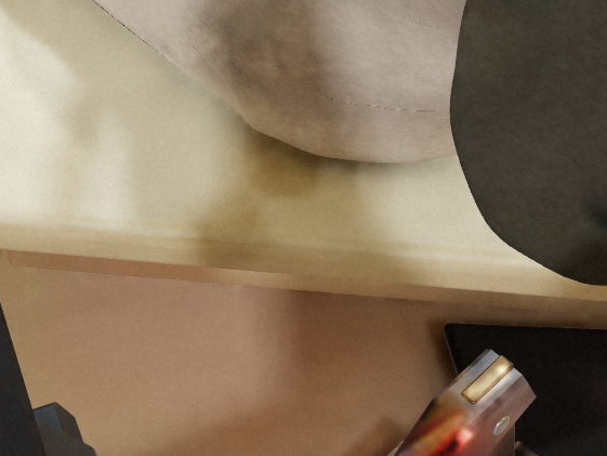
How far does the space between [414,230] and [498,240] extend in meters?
0.04

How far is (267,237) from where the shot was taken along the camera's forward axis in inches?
62.31

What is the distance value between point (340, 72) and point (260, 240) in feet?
0.34

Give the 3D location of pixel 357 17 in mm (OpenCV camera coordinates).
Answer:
(22, -87, 1487)

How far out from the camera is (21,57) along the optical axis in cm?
163.5

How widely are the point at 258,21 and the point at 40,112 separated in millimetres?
153

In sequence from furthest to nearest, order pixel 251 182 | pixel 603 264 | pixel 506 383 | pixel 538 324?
pixel 538 324 > pixel 251 182 > pixel 603 264 > pixel 506 383

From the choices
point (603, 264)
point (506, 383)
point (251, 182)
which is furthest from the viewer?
point (251, 182)

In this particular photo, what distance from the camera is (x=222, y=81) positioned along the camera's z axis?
5.146 feet

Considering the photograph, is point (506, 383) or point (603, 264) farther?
point (603, 264)

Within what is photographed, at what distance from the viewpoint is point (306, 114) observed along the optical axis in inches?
61.02

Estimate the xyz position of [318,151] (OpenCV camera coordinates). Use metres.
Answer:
(0.007, -0.034, 1.584)

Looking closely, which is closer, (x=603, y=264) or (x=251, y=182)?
(x=603, y=264)

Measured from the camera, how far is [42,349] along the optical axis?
6.302 feet

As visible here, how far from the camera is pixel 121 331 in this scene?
1923mm

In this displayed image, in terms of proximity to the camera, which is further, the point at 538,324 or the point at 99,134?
the point at 538,324

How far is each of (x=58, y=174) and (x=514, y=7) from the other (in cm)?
33.4

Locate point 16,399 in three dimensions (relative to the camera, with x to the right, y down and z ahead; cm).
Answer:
(-7.4, 4.4, 92.4)

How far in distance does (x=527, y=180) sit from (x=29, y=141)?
31.3cm

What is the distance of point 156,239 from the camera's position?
1589 mm

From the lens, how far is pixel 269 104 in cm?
155.0

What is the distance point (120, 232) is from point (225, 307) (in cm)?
34.2

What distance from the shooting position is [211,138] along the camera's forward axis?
1.61m
